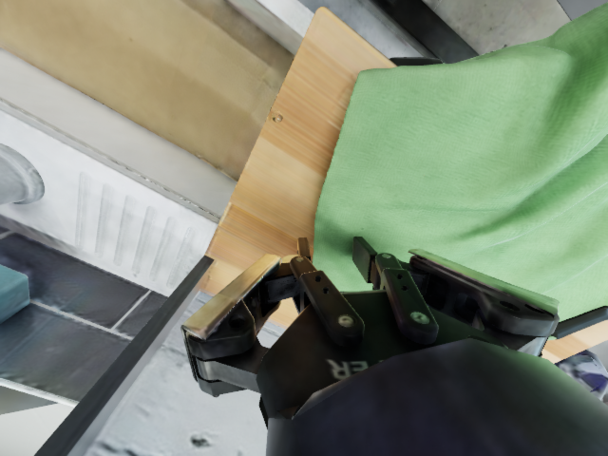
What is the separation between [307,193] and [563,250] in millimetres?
207

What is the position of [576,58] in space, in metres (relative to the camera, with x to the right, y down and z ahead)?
(0.157, -0.098, 0.119)

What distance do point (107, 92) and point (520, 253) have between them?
426 mm

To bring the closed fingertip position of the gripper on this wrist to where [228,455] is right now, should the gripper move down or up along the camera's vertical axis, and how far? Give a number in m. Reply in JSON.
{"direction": "down", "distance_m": 0.140}

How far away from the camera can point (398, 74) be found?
0.399 ft

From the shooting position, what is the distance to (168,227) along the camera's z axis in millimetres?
189

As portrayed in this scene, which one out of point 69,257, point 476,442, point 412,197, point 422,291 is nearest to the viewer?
point 476,442

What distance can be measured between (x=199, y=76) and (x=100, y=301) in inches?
9.39

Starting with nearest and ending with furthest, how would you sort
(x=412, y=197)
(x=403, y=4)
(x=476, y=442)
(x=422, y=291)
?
(x=476, y=442)
(x=422, y=291)
(x=412, y=197)
(x=403, y=4)

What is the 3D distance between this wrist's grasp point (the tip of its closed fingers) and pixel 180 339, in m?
0.151

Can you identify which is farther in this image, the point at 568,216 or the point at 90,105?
the point at 90,105

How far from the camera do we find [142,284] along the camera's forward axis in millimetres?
223

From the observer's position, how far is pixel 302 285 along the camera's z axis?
0.099 meters

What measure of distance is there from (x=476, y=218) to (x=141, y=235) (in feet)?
0.940

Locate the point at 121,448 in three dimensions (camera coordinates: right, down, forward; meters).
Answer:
(-0.108, 0.131, 0.122)

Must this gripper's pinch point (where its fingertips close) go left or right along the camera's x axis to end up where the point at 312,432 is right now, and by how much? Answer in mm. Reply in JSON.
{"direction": "left", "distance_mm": 20}

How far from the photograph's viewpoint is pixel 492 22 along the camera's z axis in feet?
1.696

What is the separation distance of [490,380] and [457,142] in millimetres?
148

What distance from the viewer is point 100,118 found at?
208 millimetres

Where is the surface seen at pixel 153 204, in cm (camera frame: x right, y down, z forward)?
(-13.0, -2.0, 17.7)

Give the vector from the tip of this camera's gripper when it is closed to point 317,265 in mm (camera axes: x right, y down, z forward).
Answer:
(-9, 18, 19)

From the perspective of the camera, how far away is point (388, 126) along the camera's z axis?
0.133 meters

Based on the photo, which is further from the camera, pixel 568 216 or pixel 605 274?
pixel 605 274

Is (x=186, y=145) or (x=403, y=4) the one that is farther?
(x=403, y=4)

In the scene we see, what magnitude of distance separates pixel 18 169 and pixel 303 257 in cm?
23.5

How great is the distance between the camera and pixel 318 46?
4.73 inches

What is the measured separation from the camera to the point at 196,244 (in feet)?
0.635
